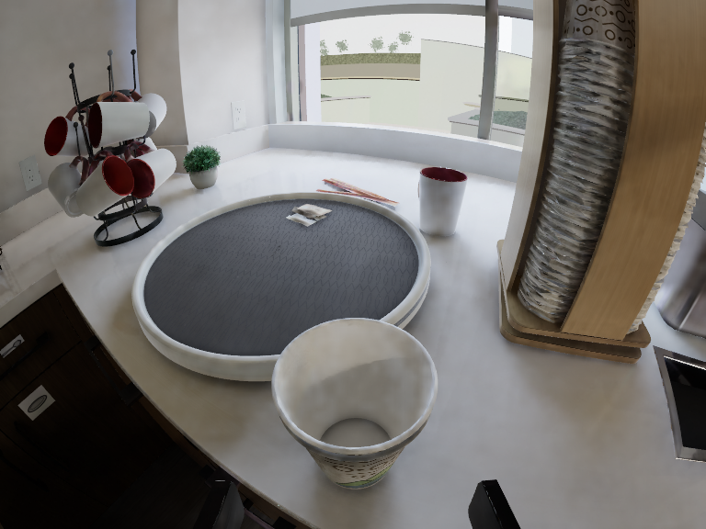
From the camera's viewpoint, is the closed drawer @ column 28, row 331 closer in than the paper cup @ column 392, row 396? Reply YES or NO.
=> NO.
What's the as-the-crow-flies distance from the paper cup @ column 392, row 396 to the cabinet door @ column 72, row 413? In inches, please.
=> Approx. 34.6 in.
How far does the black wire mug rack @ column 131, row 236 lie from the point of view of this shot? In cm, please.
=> Approx. 54.5 cm.
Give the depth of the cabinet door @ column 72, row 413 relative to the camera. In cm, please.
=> Approx. 50.2 cm.
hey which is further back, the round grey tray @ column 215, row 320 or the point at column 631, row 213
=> The round grey tray @ column 215, row 320.
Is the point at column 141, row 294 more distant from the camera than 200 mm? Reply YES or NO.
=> YES.
